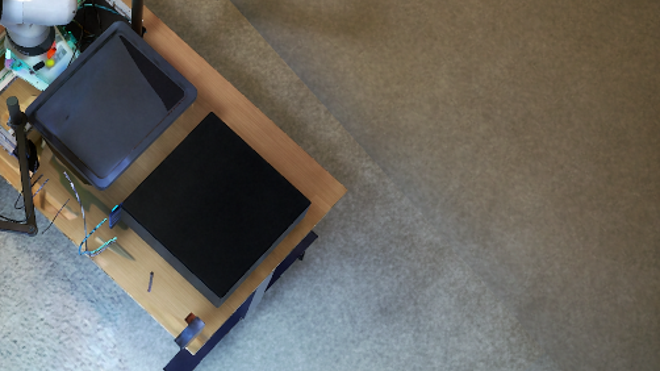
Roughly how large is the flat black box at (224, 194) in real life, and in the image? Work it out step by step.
Real span ≈ 36.4 cm
Edges: (165, 260), (261, 155)
Apparent span = √((261 − 165)² + (260 − 155)²) = 142 px
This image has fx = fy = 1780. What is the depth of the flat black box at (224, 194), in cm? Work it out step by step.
Distance from the camera = focal length × real span ÷ apparent span = 1780 × 36.4 ÷ 142 = 456.3 cm
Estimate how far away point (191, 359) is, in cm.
520.7
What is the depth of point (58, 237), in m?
5.37
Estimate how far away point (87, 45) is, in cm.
468.3
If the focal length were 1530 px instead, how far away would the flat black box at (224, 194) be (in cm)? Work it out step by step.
Distance from the camera = focal length × real span ÷ apparent span = 1530 × 36.4 ÷ 142 = 392.2 cm
